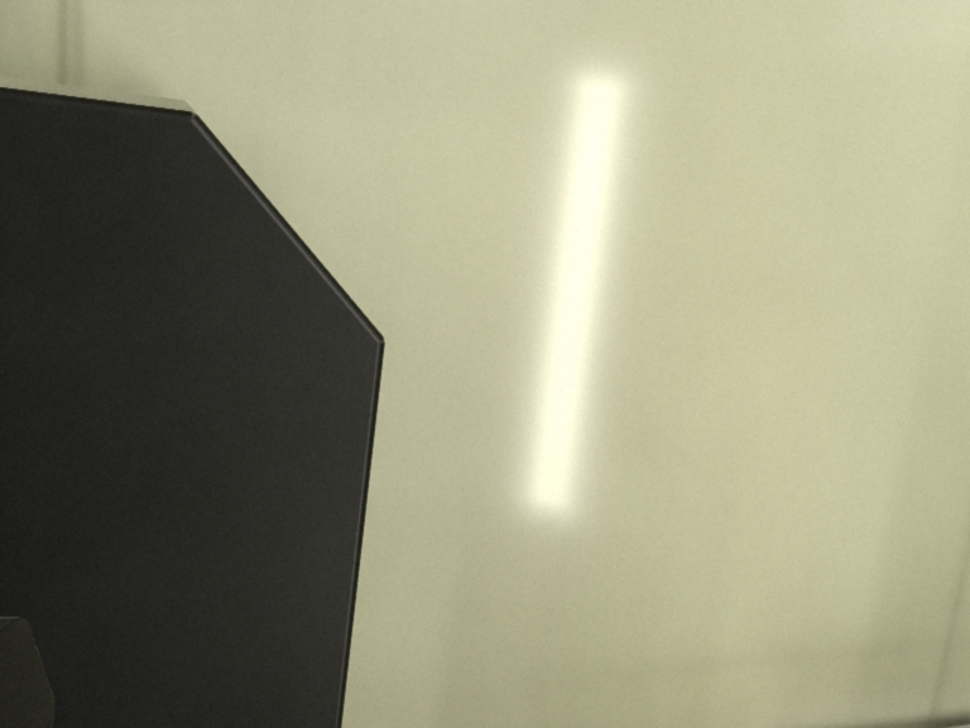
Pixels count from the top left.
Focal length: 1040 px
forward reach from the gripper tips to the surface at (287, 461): 18.6 cm
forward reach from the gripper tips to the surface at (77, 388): 17.8 cm
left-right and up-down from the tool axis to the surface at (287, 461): left 6.3 cm / down 11.0 cm
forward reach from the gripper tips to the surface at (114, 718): 15.0 cm
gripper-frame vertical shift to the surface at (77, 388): down 7.8 cm
